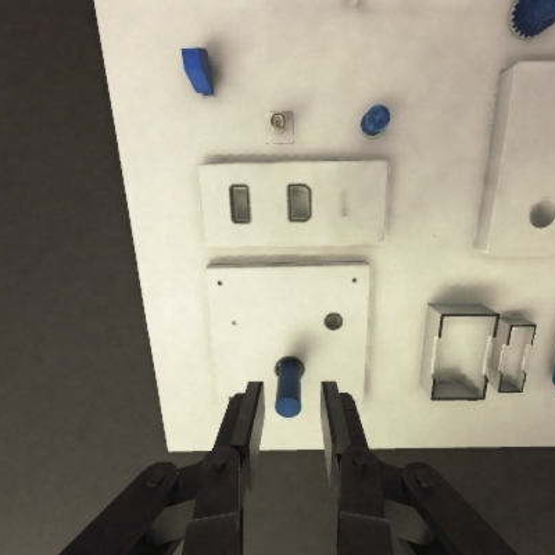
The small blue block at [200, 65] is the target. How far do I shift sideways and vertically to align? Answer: left 1.8 inches, up 6.1 inches
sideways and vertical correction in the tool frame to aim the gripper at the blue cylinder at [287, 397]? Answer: left 0.1 inches, down 0.9 inches
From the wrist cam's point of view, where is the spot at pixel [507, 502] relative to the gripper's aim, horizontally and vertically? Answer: right 7.7 inches, down 7.1 inches
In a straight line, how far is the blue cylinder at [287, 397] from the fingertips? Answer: 1.6 inches
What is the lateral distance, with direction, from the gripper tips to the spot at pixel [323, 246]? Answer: right 0.8 inches
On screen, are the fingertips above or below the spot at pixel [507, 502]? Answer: above
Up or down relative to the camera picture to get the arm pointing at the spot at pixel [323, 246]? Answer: up
